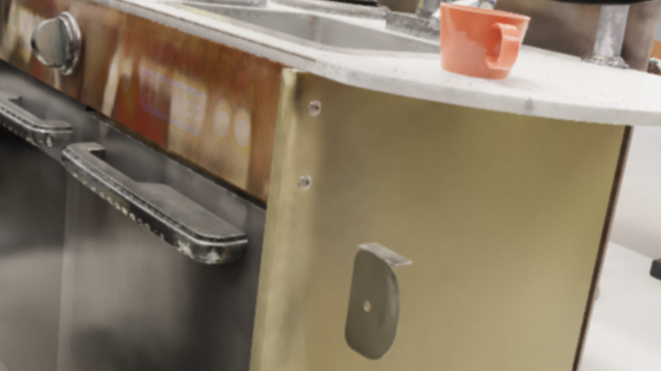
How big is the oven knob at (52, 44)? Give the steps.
Real size: about 4.3 cm
Opposite edges: (52, 18), (52, 67)
Size in the image = 67 - 18 = 49 px
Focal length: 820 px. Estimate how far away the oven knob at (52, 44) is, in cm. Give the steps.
Depth = focal length * real size / size in the image = 820 * 4.3 / 49 = 72.0 cm
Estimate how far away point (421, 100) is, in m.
0.567
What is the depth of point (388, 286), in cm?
48.4
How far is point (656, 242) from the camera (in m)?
2.231
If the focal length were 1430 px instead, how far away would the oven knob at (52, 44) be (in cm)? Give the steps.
Depth = focal length * real size / size in the image = 1430 * 4.3 / 49 = 125.5 cm
